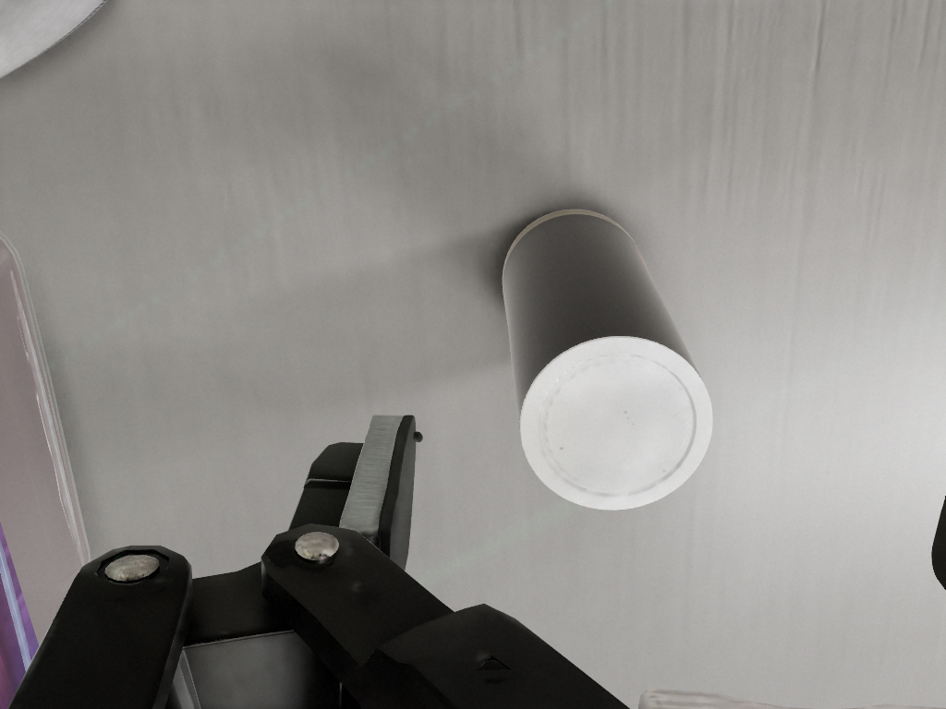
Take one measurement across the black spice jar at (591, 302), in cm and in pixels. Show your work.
Real size ≈ 3.7 cm
Edge pixels: (508, 328), (654, 284)
Apparent size = √((654 - 508)² + (328 - 284)²) = 152 px
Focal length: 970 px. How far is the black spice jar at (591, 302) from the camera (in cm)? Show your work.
Distance from the camera = focal length × real size / apparent size = 970 × 3.7 / 152 = 23.6 cm
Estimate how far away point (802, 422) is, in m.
0.303
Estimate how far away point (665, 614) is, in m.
0.335
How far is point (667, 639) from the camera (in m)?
0.340
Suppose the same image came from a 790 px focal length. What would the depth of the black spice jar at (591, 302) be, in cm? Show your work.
Distance from the camera = focal length × real size / apparent size = 790 × 3.7 / 152 = 19.2 cm
